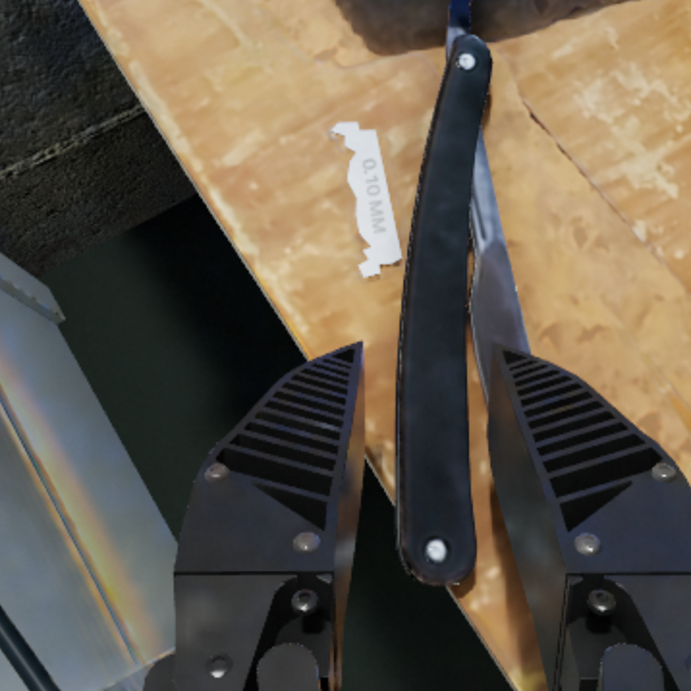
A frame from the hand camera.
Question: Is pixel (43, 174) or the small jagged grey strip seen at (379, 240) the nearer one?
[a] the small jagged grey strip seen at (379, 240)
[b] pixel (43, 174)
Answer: a

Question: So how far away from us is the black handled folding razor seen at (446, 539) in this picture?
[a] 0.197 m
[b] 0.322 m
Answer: a

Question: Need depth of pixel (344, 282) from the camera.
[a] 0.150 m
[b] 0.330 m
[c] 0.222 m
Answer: c

